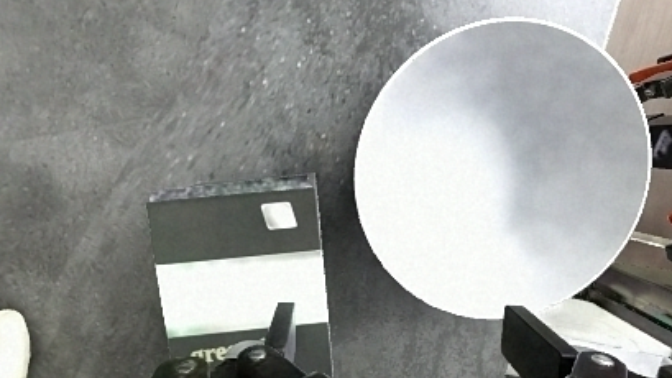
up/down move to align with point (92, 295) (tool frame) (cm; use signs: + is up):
-4.1
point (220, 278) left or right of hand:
left
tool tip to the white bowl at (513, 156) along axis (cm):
11.9
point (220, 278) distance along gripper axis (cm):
2.6
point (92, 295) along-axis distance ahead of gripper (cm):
10.9
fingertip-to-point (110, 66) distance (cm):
24.5
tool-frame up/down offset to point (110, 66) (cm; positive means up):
12.5
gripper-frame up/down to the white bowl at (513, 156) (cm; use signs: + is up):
6.3
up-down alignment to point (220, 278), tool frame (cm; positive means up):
0.4
